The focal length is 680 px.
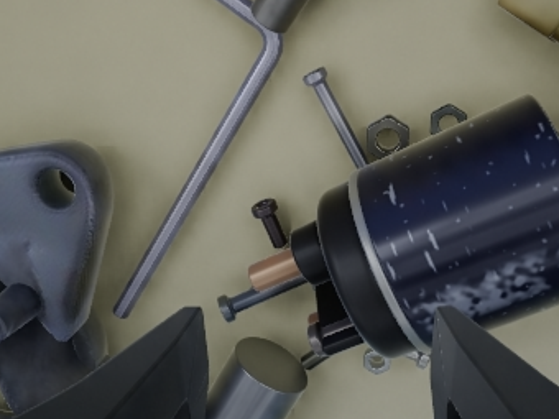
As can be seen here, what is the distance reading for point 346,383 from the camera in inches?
8.33

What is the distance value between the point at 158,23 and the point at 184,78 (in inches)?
0.62

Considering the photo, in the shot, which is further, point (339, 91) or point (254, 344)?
point (254, 344)

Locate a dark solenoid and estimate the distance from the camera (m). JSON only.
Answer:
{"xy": [503, 211], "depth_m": 0.136}

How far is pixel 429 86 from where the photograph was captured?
178 mm

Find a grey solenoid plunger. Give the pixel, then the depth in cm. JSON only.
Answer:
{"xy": [230, 409], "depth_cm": 19.3}

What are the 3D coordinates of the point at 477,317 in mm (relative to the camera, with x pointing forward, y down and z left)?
(147, 24, -44)

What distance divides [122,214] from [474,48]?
0.113m

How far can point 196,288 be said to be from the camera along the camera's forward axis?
211 millimetres

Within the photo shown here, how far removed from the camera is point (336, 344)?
0.522ft

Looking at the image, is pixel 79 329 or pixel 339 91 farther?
pixel 79 329

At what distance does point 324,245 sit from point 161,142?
6.9 centimetres

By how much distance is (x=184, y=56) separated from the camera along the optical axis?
0.189 metres

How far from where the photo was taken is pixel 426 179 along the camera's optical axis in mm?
146

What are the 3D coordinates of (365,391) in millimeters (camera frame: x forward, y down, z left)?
(211, 58, -27)

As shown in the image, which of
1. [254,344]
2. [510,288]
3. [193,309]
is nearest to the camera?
[193,309]

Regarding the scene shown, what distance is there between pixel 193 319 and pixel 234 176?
0.337 ft

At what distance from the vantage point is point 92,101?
0.198m

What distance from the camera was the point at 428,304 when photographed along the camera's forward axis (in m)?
0.145
